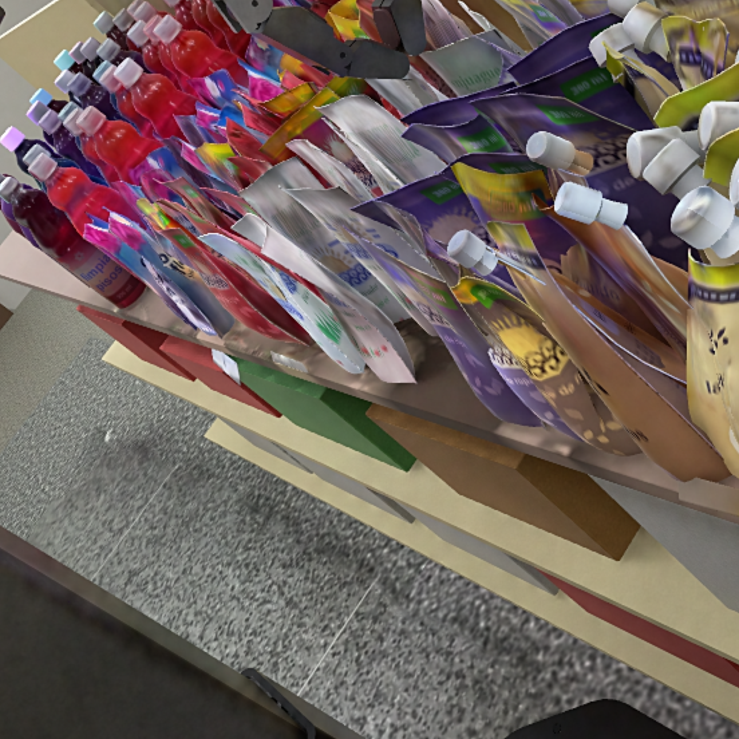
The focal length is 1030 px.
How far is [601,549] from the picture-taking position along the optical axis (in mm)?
1119

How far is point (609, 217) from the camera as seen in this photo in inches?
19.65

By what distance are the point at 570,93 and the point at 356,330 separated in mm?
296

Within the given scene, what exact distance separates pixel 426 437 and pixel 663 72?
1.913 feet

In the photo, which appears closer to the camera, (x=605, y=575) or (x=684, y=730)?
(x=605, y=575)

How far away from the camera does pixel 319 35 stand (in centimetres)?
78.1

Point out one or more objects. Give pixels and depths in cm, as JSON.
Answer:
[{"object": "white sachet", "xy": [277, 283], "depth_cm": 90.3}, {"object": "brown pouch", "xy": [635, 402], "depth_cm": 57.5}]

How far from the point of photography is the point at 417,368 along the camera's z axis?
898mm

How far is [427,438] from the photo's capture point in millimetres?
1169

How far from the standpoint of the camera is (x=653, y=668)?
4.794 feet

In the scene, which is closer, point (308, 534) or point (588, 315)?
point (588, 315)

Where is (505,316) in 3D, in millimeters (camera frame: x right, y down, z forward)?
(80, -31, 609)

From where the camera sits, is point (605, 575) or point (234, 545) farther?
point (234, 545)

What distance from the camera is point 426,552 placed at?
194.0 cm

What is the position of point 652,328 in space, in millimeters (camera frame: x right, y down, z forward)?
(162, -23, 596)

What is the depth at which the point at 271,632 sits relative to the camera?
2.30 meters

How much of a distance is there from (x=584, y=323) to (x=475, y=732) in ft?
4.45

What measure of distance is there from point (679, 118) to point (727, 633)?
63.3cm
